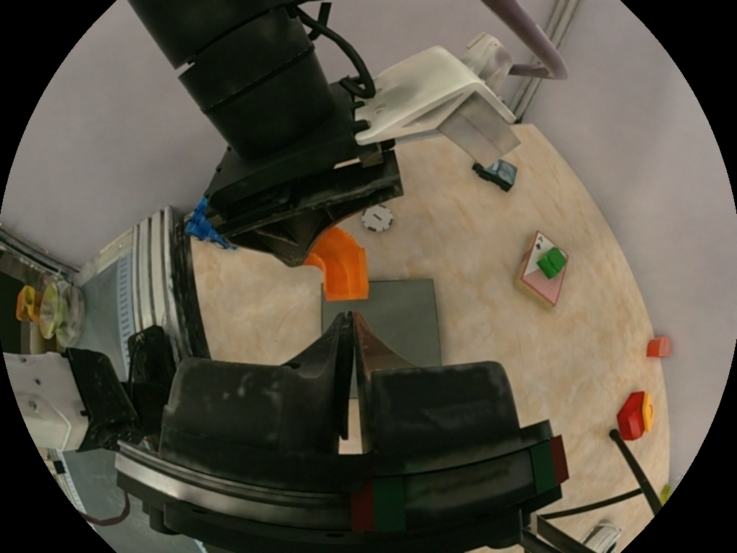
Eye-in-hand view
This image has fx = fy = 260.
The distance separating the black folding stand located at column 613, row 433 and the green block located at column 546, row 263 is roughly 308 mm.
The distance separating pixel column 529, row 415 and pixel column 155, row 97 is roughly 597 mm.
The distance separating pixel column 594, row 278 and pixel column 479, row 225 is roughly 234 mm.
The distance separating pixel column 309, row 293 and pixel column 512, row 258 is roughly 269 mm.
